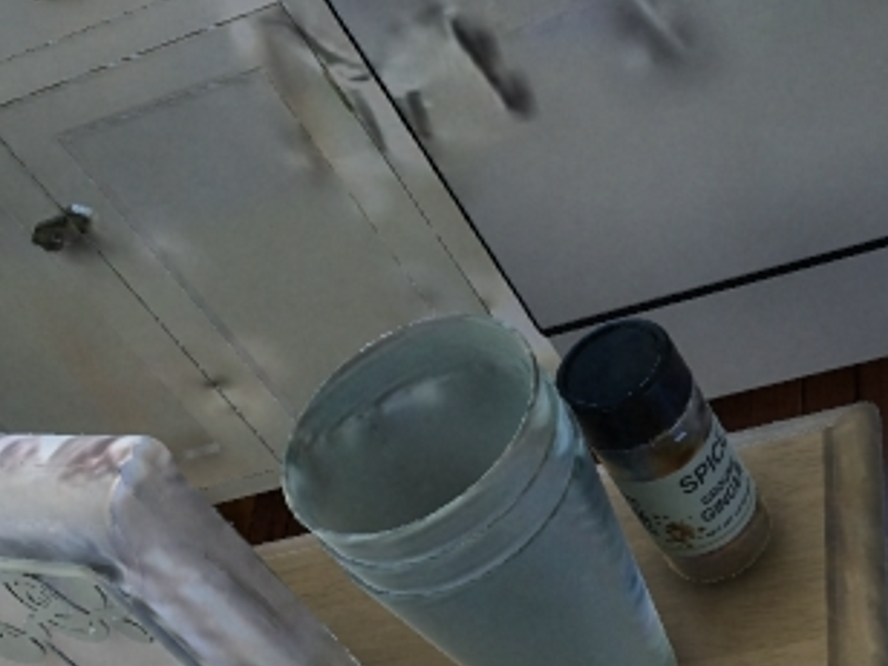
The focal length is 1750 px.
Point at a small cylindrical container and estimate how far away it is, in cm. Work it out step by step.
Pixel: (650, 393)
Edge pixels: (611, 481), (717, 421)
Size in the image = √((717 − 611)² + (481 − 421)²) = 122 px
Real size ≈ 4.3 cm
Distance from the camera = focal length × real size / size in the image = 1750 × 4.3 / 122 = 61.7 cm
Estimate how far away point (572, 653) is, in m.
0.579
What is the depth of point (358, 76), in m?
1.660
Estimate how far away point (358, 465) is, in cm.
58.6
